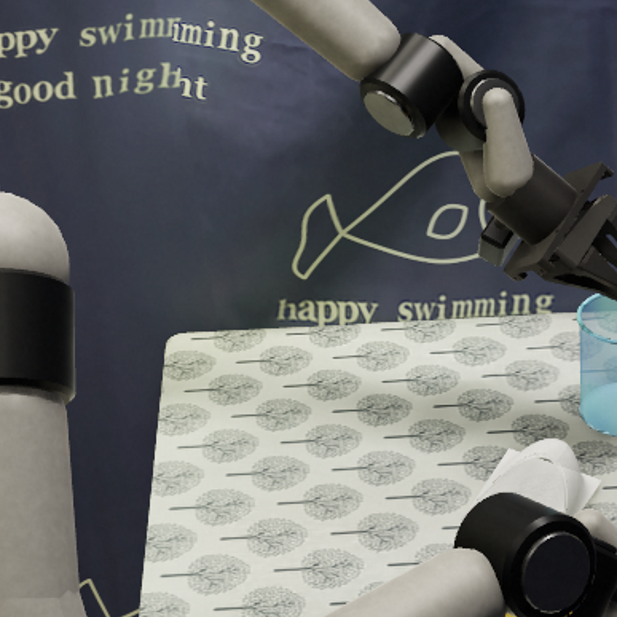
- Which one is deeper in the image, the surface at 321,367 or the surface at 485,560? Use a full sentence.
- Of the surface at 485,560 and the surface at 321,367, the one sitting further away is the surface at 321,367.
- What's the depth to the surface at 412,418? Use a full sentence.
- The distance between the lens and the surface at 412,418 is 1.77 m.
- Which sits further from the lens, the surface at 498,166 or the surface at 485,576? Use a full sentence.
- As for the surface at 485,576 and the surface at 498,166, the farther away is the surface at 498,166.
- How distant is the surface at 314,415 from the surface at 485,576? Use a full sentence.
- In the real scene, the surface at 485,576 and the surface at 314,415 are separated by 0.68 m, point to point.
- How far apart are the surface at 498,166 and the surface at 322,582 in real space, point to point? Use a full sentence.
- The direct distance between the surface at 498,166 and the surface at 322,582 works out to 0.35 m.
